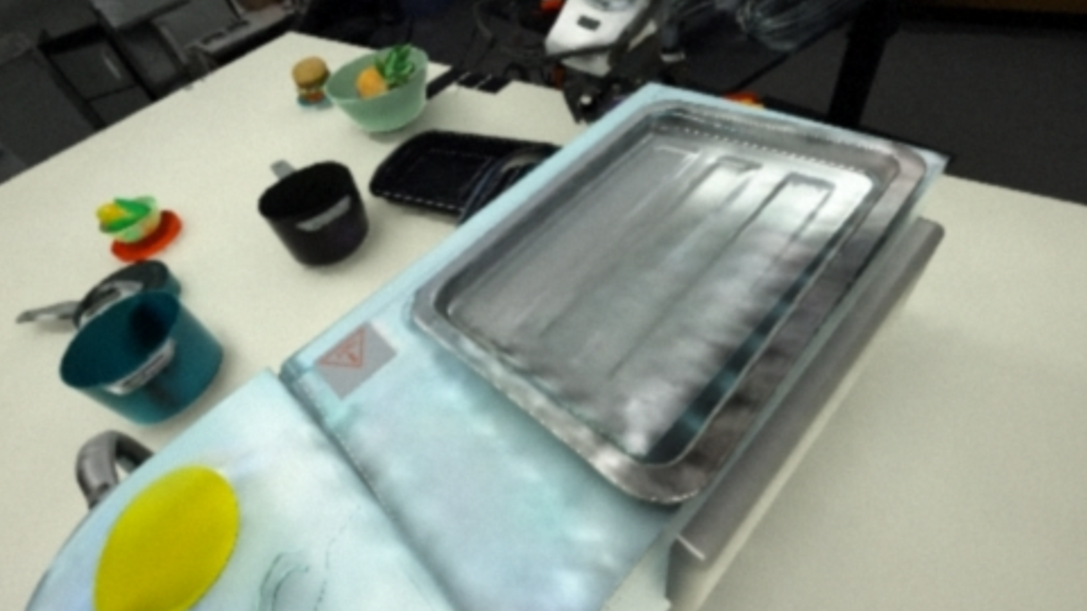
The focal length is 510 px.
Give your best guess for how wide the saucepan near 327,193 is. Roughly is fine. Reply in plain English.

roughly 13 centimetres

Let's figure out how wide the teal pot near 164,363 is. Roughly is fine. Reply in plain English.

I'd say 15 centimetres.

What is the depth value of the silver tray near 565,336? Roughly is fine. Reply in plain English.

Its depth is about 24 centimetres.

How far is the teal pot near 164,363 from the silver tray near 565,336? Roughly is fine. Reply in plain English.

Roughly 39 centimetres in a straight line.

